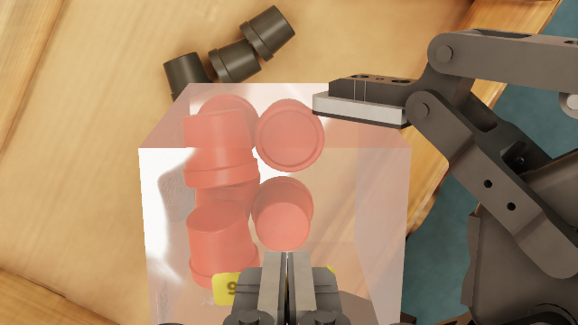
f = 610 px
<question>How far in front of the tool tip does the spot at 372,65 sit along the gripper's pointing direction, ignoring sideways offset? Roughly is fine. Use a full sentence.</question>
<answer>The approach depth from the fingertips to the spot at 372,65 is about 10 inches.</answer>
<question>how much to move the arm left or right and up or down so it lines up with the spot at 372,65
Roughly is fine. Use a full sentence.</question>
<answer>Lining the jaws up with the spot at 372,65 requires a translation of 2 inches right and 1 inch up.</answer>
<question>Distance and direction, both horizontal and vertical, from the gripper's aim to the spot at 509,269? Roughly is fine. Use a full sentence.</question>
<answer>Lining up the fingers on the spot at 509,269 means moving them 3 inches right and 0 inches up.</answer>
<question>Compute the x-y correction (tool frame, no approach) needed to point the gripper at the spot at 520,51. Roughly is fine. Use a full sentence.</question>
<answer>The alignment correction needed for the spot at 520,51 in the gripper's own frame is 3 inches right and 3 inches up.</answer>
